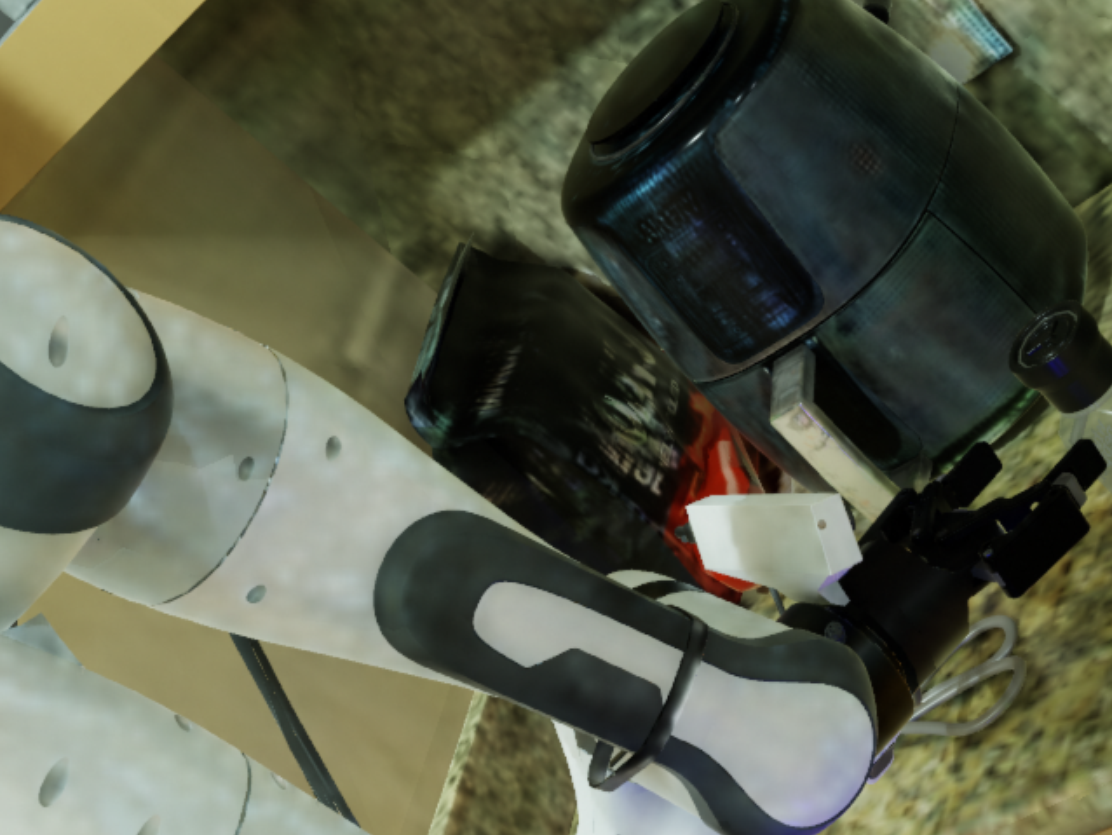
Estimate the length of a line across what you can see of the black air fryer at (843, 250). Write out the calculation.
Real size ≈ 37.2 cm
Endpoints: (641, 49), (1016, 423)
Apparent size = sqrt((1016 - 641)^2 + (423 - 49)^2) = 530 px
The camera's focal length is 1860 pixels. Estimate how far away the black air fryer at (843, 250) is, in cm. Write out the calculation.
Depth = focal length * real size / apparent size = 1860 * 37.2 / 530 = 130.6 cm
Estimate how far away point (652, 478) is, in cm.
147.2
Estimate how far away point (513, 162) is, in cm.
153.5
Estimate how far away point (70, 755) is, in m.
0.52
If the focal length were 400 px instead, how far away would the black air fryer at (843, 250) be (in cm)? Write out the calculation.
Depth = focal length * real size / apparent size = 400 * 37.2 / 530 = 28.1 cm
